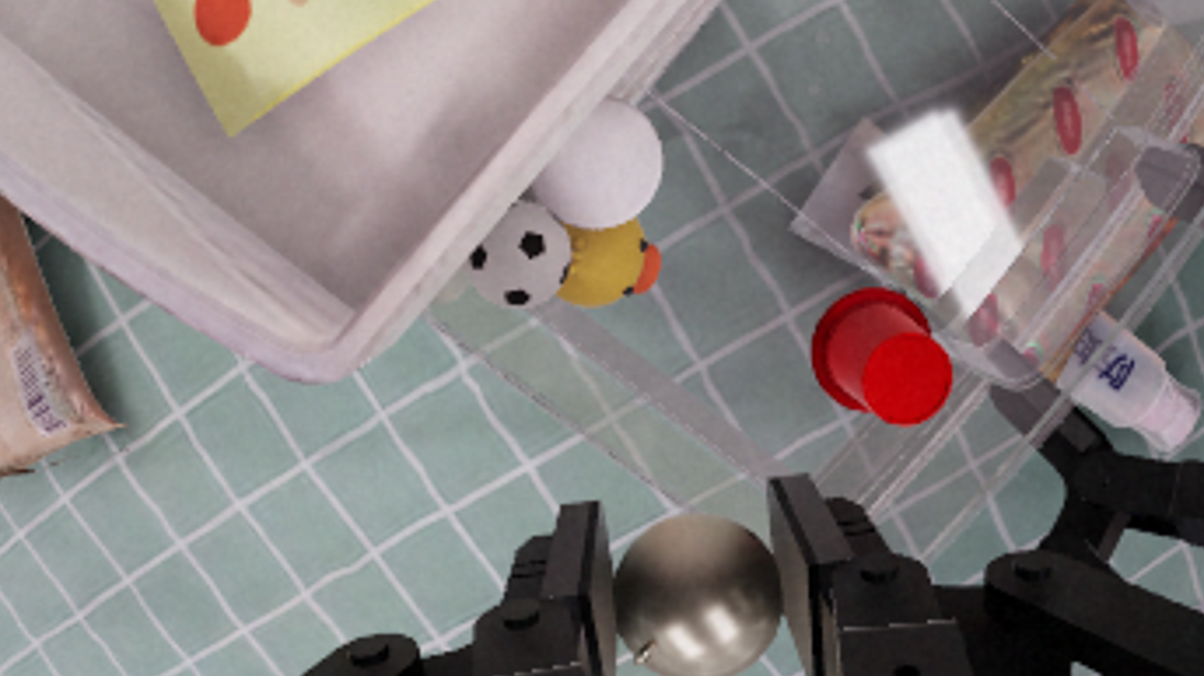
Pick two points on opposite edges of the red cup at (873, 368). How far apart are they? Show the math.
Real size ~ 2.9 cm
Opposite edges: (840, 402), (923, 319)
Size in pixels = sqrt((923 - 840)**2 + (402 - 319)**2) = 117 px
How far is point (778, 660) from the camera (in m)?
0.395
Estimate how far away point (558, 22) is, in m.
0.151
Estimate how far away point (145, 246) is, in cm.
12.2
